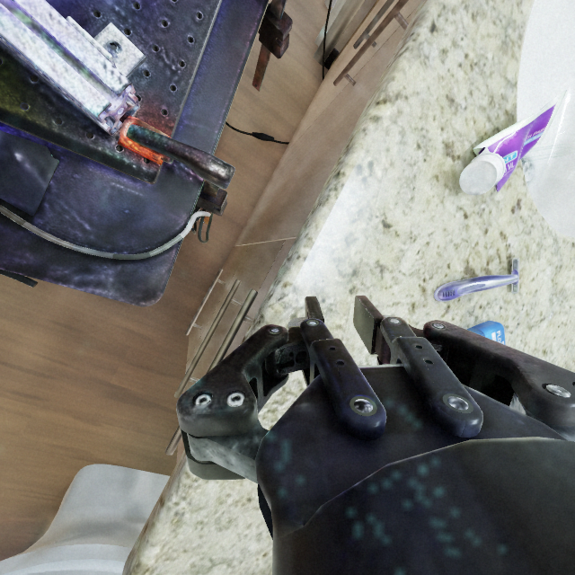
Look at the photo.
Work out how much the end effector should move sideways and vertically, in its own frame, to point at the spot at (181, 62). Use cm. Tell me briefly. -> It's 13.5 cm left and 20.0 cm up.
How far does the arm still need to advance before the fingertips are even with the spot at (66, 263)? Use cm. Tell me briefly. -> That'd be 10.4 cm.
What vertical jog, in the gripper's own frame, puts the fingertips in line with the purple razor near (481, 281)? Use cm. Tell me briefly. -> It's 1.3 cm down in the gripper's frame.
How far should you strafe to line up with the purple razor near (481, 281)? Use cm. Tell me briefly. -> I'd say 17.3 cm right.
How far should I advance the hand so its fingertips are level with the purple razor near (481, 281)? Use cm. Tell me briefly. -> 9.5 cm more.
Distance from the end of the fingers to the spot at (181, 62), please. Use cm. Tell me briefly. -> The gap is 29.6 cm.
